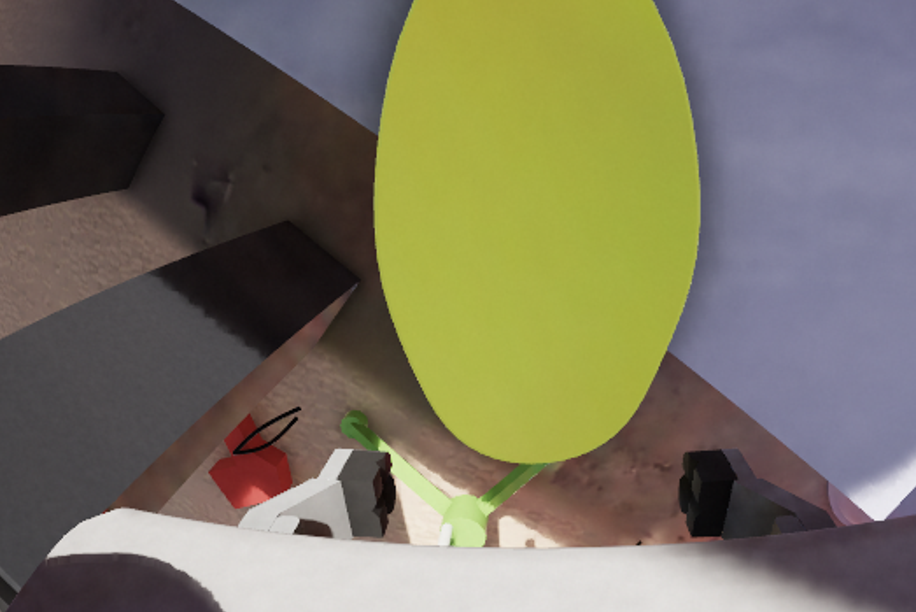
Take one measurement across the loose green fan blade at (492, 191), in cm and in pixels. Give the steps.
True size: about 8.4 cm
Edges: (375, 191), (700, 191)
Size in the image = 700 - 375 = 325 px
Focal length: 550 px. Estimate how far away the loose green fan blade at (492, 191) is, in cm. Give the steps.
Distance from the camera = focal length * true size / size in the image = 550 * 8.4 / 325 = 14.2 cm
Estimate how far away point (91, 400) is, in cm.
27.5
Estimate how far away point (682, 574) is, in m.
0.082
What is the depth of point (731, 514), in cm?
12.4
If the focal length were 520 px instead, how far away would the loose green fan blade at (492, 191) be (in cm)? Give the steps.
Distance from the camera = focal length * true size / size in the image = 520 * 8.4 / 325 = 13.4 cm
